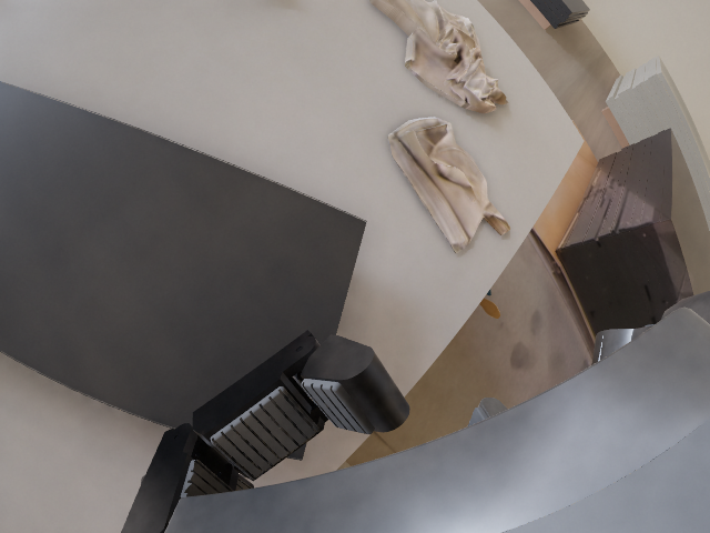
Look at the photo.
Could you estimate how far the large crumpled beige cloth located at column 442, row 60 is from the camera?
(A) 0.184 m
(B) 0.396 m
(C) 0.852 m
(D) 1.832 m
(B) 0.396 m
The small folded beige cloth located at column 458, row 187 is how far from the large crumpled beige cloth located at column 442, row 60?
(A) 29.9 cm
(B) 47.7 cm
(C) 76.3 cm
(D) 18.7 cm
(D) 18.7 cm
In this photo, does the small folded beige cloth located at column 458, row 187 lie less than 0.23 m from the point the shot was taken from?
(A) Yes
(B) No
(B) No
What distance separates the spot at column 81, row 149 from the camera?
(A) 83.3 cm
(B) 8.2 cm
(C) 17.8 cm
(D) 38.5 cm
(C) 17.8 cm
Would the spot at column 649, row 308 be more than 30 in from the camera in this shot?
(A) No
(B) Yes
(B) Yes
